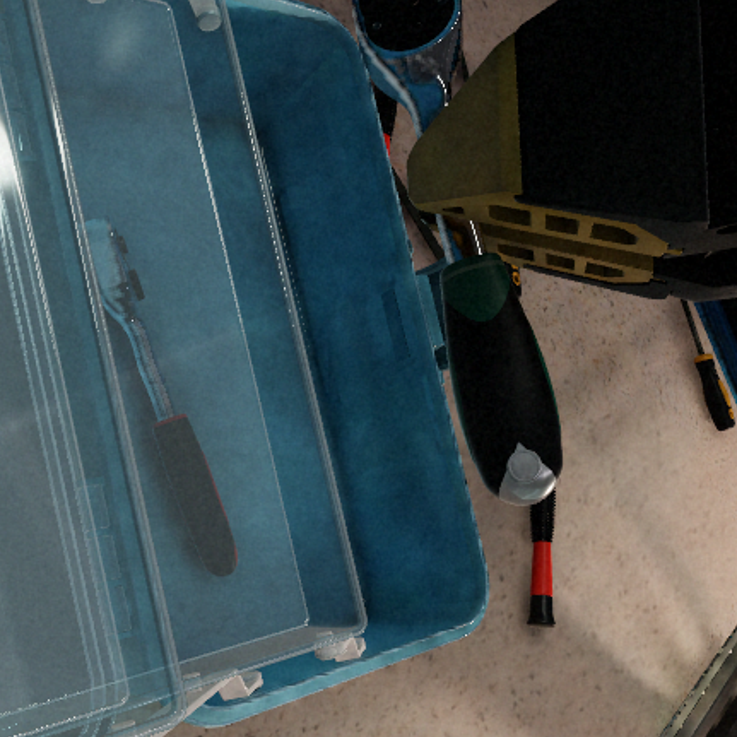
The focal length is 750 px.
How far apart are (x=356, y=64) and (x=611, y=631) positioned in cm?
35.3

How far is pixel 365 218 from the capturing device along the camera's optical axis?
35.3cm

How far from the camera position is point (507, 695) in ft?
1.292

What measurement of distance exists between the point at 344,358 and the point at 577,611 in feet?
0.737

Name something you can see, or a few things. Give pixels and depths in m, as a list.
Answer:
- ratchet wrench (491, 390): 0.188 m

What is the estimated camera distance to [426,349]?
1.071 feet

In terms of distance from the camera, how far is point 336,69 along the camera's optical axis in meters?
0.363

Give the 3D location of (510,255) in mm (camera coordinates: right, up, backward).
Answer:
(38, 28, -229)

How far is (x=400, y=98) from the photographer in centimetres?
21.7

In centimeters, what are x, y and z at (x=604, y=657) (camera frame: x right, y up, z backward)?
(14.2, -18.1, -45.8)

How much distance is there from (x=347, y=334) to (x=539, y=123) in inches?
7.54

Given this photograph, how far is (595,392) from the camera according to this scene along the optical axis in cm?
53.6

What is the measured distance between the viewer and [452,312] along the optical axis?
0.199 metres

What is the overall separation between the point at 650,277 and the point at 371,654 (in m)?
0.148

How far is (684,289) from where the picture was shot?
8.32 inches
